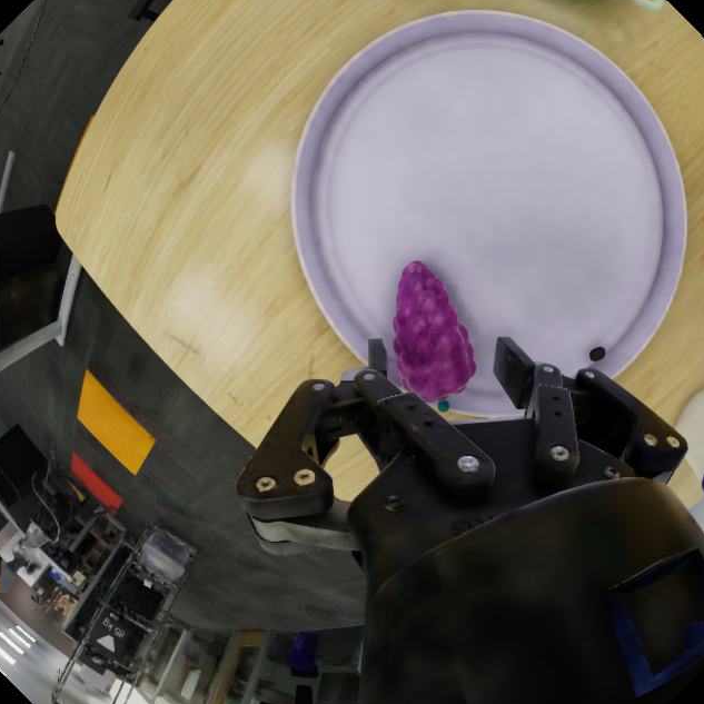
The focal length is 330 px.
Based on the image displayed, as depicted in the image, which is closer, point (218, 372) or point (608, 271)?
point (608, 271)

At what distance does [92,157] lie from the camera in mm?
180

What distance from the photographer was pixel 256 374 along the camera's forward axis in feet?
0.777

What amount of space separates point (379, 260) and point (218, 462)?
1.652 metres

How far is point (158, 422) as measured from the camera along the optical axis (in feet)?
4.946

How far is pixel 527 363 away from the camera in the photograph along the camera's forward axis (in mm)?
128

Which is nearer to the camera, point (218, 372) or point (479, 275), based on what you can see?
point (479, 275)

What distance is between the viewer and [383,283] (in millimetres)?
190

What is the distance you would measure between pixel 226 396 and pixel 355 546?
8.19 inches

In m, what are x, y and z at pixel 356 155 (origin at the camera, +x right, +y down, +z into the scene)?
(0.003, -0.110, 0.160)

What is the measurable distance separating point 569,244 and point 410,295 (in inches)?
4.16

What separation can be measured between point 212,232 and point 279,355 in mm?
98

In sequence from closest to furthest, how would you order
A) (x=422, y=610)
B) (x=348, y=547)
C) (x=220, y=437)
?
(x=422, y=610)
(x=348, y=547)
(x=220, y=437)

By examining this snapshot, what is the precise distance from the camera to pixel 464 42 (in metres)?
0.117

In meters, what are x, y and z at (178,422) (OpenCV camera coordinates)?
(-0.880, 0.355, 1.469)

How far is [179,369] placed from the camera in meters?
0.250

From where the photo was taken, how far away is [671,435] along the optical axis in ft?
0.221
